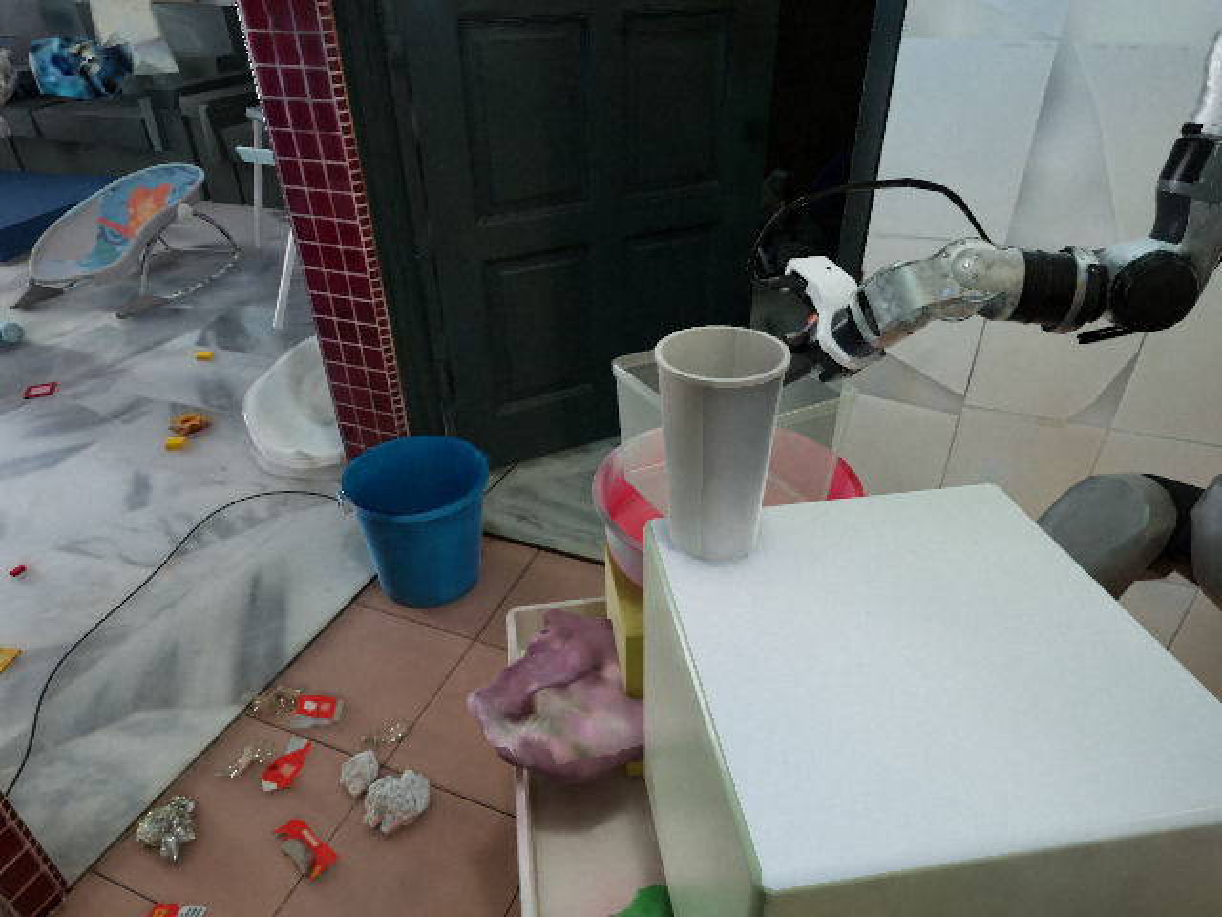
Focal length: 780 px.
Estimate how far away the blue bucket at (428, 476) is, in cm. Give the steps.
Physical size ≈ 35.0 cm
Opposite edges: (402, 605), (417, 435)
Size in pixels = √((417 − 402)² + (605 − 435)²) = 171 px
Depth = focal length × physical size / size in pixels = 780 × 35.0 / 171 = 159.6 cm
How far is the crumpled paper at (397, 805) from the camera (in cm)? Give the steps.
Physical size ≈ 8.2 cm
Opposite edges: (384, 777), (406, 824)
Size in pixels = √((406 − 384)² + (824 − 777)²) = 52 px
Depth = focal length × physical size / size in pixels = 780 × 8.2 / 52 = 123.0 cm
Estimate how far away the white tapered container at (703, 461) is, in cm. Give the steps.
Physical size ≈ 16.6 cm
Opposite edges: (722, 327), (722, 561)
Size in pixels = 561 − 327 = 234 px
Depth = focal length × physical size / size in pixels = 780 × 16.6 / 234 = 55.3 cm
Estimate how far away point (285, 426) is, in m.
2.094
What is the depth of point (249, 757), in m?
1.288
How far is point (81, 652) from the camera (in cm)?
147.9
